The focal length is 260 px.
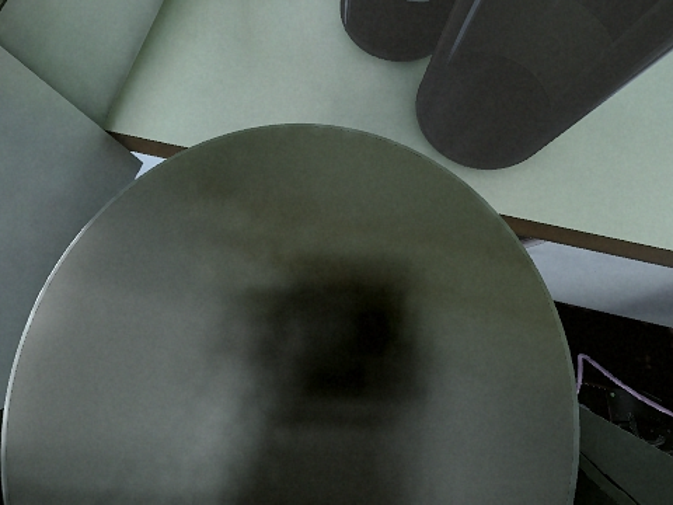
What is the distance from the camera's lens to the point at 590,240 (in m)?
0.156

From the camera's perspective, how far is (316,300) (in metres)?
0.039

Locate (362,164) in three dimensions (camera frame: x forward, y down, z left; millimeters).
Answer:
(45, -15, -4)

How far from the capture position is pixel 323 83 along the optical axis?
0.162 metres

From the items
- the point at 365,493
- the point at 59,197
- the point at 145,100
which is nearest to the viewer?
the point at 365,493

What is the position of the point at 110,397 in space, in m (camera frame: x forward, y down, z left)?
(0.033, 0.019, 0.030)

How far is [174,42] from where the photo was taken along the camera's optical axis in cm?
16.4

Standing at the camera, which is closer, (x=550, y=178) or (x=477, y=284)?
(x=477, y=284)

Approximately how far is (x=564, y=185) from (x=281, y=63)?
0.184 m

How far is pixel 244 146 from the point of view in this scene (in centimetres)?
4.5

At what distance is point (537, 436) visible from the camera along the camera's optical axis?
1.39 inches

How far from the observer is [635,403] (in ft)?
1.679

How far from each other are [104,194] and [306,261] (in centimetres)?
18.9

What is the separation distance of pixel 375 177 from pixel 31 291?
200 mm

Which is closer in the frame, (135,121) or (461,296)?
(461,296)

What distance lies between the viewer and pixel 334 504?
0.032 metres

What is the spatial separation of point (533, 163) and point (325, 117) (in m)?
0.124

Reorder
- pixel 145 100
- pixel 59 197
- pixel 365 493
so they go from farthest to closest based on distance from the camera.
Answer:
pixel 145 100, pixel 59 197, pixel 365 493

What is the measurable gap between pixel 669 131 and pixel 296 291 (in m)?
0.252

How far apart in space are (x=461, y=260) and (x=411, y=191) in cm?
1.4

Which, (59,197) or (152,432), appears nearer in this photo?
(152,432)

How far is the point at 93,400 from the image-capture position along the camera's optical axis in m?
0.033

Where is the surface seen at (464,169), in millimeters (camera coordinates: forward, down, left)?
(154, -49, -73)
